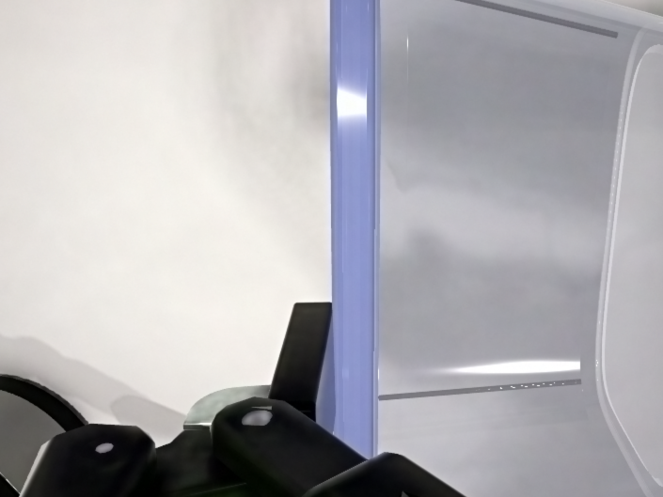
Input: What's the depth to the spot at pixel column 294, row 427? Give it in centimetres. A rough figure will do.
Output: 11 centimetres.
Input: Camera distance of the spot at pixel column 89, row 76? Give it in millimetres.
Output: 281 millimetres.
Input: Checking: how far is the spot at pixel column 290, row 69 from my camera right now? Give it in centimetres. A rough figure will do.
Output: 26 centimetres.
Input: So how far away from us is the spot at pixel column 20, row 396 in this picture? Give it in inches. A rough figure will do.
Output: 13 inches.
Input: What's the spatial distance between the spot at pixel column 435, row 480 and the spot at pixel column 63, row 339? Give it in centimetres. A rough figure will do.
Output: 25 centimetres.
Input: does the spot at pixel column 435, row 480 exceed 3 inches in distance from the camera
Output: Yes.
